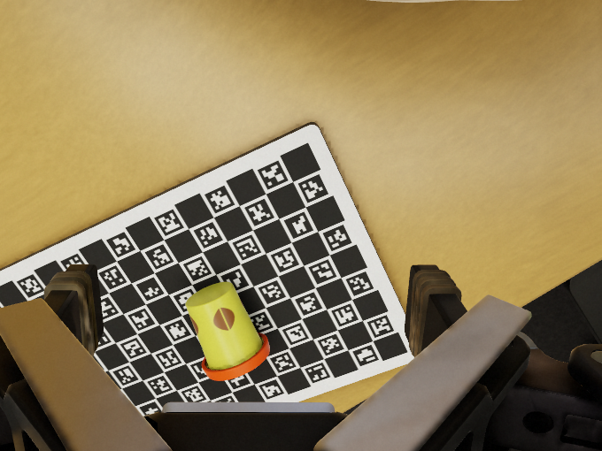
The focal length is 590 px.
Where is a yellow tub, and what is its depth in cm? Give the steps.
Pixel: (228, 340)
Edges: (202, 289), (239, 363)
Apparent span = sqrt((239 - 202)^2 + (363 - 289)^2) = 83 px
True span: about 5.9 cm
Distance = focal length * true span / apparent span = 590 * 5.9 / 83 = 41.9 cm
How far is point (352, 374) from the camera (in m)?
0.46
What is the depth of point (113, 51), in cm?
36.6
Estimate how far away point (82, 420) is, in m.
0.08
